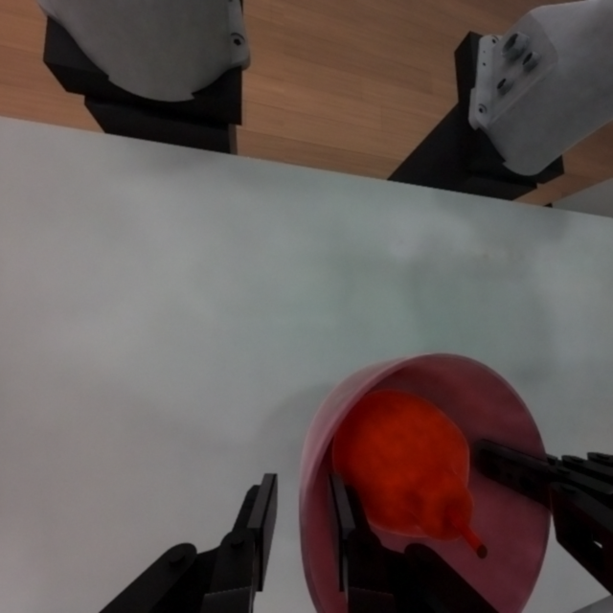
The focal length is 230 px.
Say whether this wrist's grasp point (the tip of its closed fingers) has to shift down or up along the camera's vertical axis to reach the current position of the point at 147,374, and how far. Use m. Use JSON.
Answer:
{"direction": "up", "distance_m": 0.033}

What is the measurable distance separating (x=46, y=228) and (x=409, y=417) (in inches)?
13.53

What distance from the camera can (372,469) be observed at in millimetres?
125

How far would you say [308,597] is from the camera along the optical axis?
0.788ft

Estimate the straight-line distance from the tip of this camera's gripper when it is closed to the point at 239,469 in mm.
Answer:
152

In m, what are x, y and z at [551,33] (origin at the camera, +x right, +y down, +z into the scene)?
(0.290, -0.324, 0.273)

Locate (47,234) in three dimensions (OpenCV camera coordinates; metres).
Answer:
(-0.242, -0.068, 0.215)

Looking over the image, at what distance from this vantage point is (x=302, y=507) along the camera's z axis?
101 millimetres

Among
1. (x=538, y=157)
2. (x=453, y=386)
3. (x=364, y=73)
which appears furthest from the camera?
(x=364, y=73)

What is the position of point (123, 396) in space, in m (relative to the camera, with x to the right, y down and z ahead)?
(-0.173, 0.085, 0.217)

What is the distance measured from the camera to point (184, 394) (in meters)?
0.230

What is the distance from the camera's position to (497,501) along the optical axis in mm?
150

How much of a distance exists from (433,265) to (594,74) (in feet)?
0.808

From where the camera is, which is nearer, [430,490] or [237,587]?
[237,587]

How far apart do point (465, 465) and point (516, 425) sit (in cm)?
4.3

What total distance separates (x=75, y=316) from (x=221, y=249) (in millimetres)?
147

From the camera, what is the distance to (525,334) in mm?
350

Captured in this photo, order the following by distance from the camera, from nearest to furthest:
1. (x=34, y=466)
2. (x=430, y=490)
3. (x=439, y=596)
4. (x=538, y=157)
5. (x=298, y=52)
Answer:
(x=439, y=596), (x=430, y=490), (x=34, y=466), (x=538, y=157), (x=298, y=52)

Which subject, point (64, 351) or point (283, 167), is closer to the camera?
point (64, 351)

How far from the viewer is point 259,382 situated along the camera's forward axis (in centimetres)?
24.9

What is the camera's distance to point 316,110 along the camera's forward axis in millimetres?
1147

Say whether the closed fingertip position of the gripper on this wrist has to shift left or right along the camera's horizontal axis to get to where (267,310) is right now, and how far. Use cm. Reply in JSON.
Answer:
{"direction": "left", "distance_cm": 4.2}

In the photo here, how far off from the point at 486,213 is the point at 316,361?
0.348 metres

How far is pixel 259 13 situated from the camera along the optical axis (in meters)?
1.120

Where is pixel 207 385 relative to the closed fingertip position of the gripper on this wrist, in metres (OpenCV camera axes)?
(-0.100, -0.018, 0.118)

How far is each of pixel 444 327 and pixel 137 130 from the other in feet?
1.483
